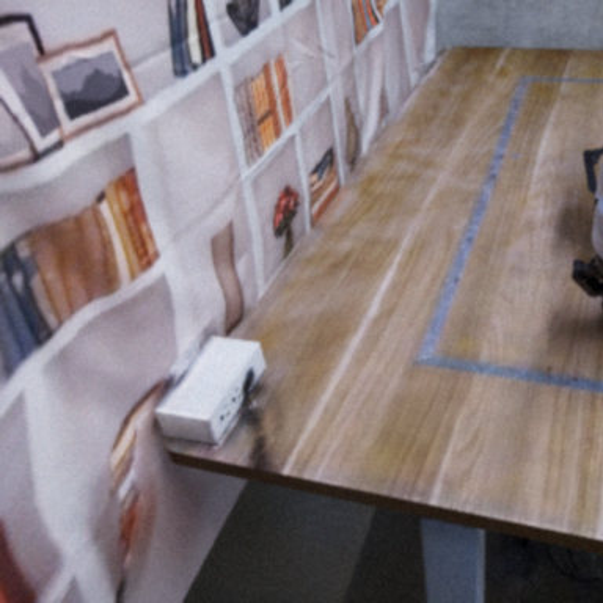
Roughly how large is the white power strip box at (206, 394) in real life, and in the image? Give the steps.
Actual span ≈ 14.4 cm
Opposite edges: (179, 438), (241, 341)
Span in the image = √((241 − 179)² + (438 − 341)²) = 115 px
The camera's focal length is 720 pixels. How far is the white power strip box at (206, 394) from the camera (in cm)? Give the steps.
Depth = focal length × actual span ÷ span in the image = 720 × 14.4 ÷ 115 = 90.2 cm
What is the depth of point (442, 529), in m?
0.801
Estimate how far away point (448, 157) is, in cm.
140.8
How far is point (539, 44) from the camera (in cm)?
188.8
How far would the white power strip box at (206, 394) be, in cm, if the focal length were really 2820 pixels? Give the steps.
Depth = focal length × actual span ÷ span in the image = 2820 × 14.4 ÷ 115 = 353.1 cm
